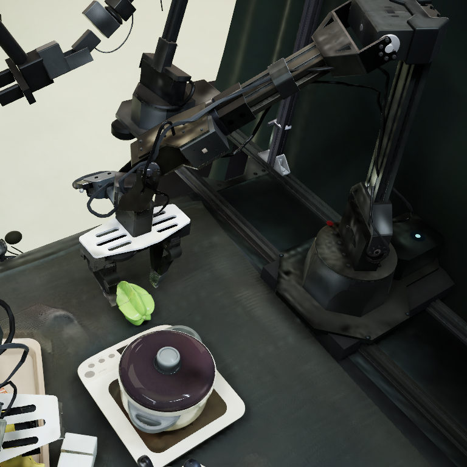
Input: Jaw opening for the dark purple pot lid at column 152, row 371?
[A] 3.5 cm
[B] 11.2 cm
[C] 6.2 cm
Output: B
Input: hey which is further back, the green star fruit at column 132, row 296 or the white block at column 71, row 441
[A] the green star fruit
[B] the white block
Output: A
